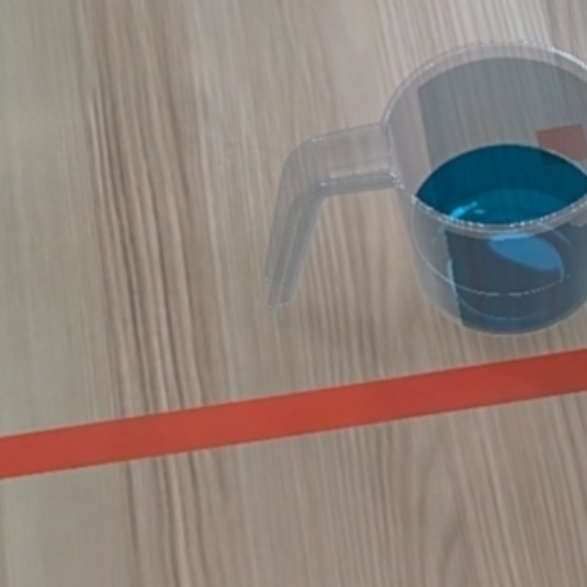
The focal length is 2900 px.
depth to the blue liquid at 480,185: 113.9 centimetres.
3D dist point 352,301 to the blue liquid at 480,185: 7.0 centimetres.
point 3,398 / point 191,181 distance: 12.8 centimetres.
point 318,584–point 260,486 distance: 5.0 centimetres.
point 352,301 observed depth: 115.5 centimetres.
point 55,372 distance from point 69,311: 3.1 centimetres.
